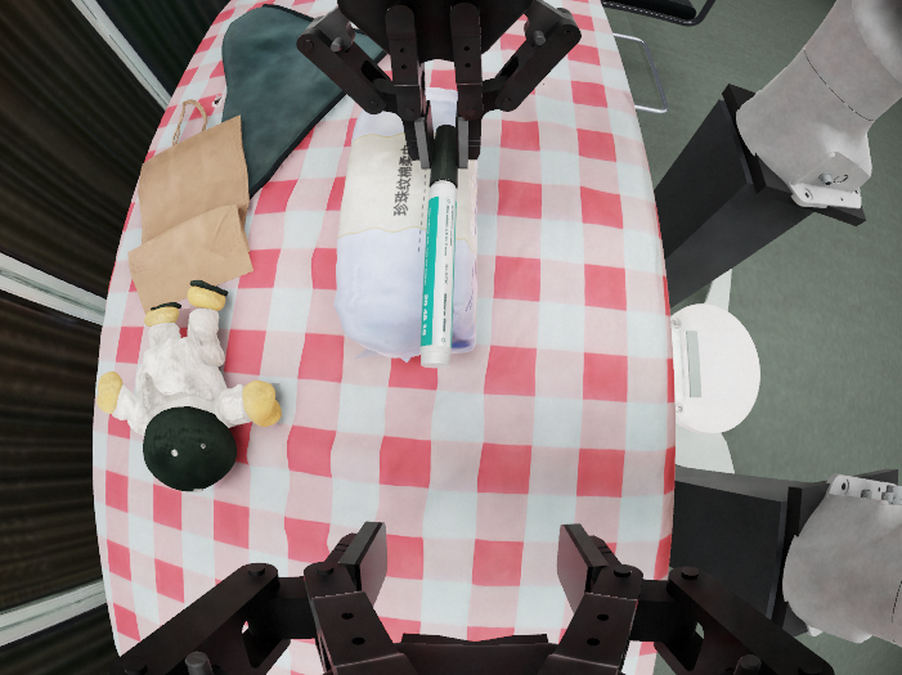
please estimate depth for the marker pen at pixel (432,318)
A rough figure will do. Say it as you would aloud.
twenty centimetres
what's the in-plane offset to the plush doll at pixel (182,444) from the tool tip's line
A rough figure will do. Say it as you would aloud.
left by twenty-two centimetres, then up by one centimetre
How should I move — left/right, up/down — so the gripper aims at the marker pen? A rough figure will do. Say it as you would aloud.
left by two centimetres, then up by nine centimetres
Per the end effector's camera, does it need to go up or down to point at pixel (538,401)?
up
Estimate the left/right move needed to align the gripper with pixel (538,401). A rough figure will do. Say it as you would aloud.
right by six centimetres
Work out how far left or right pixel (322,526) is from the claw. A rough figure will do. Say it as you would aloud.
left by thirteen centimetres
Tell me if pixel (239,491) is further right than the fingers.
nope
